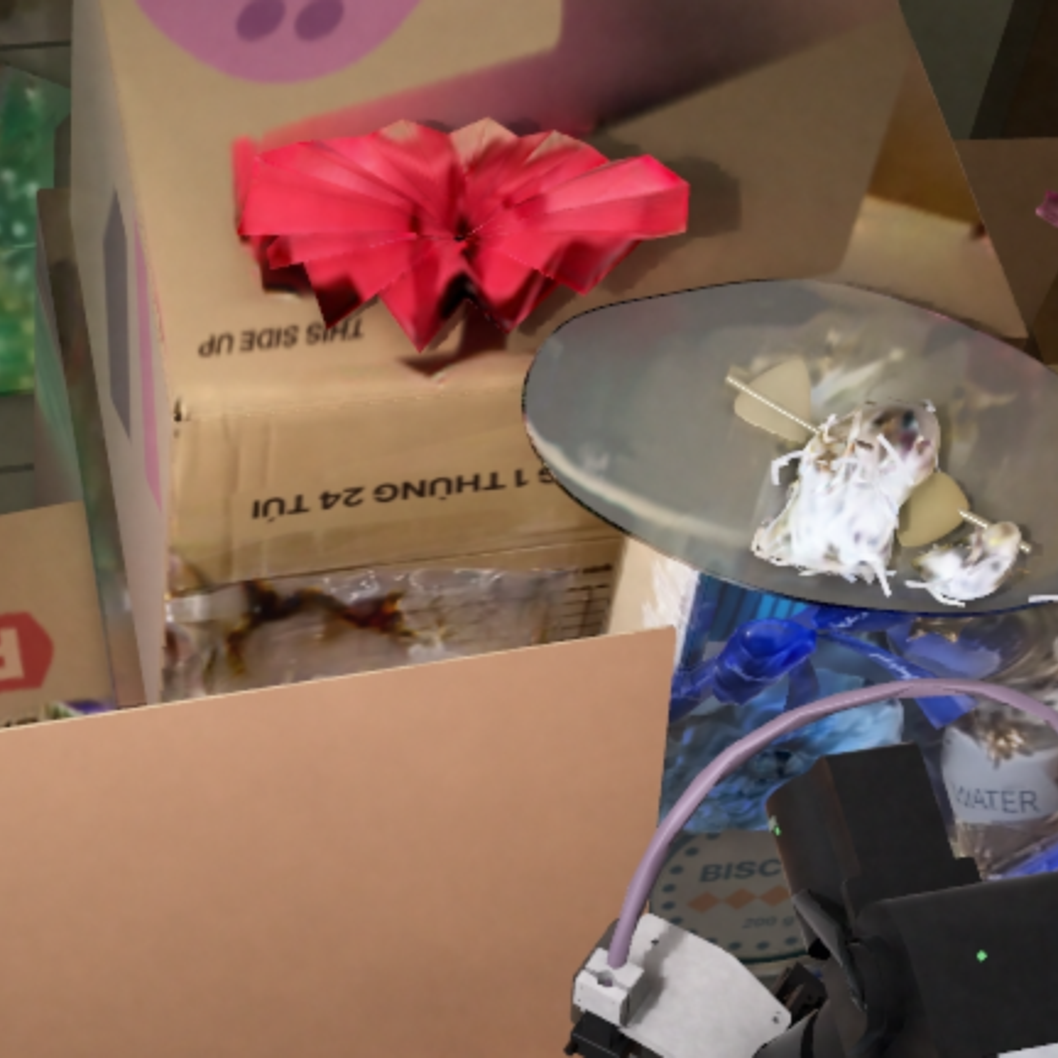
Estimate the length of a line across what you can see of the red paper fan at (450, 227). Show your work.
True size ≈ 18.8 cm
Edge pixels: (269, 264), (685, 181)
Size in the image = √((685 − 269)² + (264 − 181)²) = 424 px
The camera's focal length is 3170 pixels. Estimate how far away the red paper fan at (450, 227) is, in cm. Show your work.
Depth = focal length × true size ÷ size in the image = 3170 × 18.8 ÷ 424 = 140.6 cm
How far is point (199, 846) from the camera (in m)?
1.225
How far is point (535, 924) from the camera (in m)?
1.303
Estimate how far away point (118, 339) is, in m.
1.546
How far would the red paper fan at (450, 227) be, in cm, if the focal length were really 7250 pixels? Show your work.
Depth = focal length × true size ÷ size in the image = 7250 × 18.8 ÷ 424 = 321.5 cm
